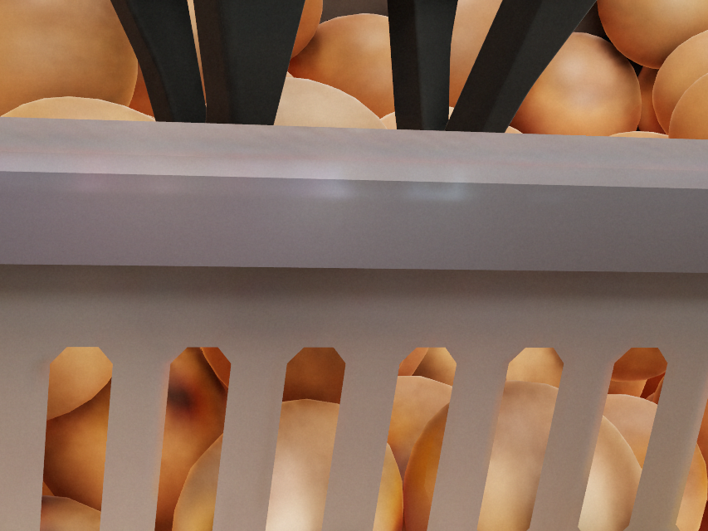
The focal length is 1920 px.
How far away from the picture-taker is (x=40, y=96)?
1.324 feet

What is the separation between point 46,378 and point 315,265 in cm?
4.8

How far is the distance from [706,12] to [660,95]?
0.103 feet

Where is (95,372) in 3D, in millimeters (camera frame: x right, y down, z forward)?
(-46, 19, 340)

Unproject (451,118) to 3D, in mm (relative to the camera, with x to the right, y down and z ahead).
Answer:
(19, -28, 367)

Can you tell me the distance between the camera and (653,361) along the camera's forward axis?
41.5cm

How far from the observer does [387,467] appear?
13.37 inches

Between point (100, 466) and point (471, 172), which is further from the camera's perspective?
point (100, 466)

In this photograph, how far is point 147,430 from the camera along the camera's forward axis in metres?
0.300

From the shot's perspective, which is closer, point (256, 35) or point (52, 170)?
point (52, 170)

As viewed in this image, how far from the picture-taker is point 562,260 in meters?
0.283

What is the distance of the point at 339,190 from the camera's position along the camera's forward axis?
0.269 metres

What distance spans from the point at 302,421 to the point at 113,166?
8.9 cm

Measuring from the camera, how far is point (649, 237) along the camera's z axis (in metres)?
0.285

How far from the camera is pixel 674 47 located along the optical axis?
551 mm

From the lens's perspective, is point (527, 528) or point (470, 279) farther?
point (527, 528)

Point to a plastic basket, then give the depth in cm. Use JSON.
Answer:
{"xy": [312, 220], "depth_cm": 27.0}

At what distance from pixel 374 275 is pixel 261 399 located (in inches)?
1.08
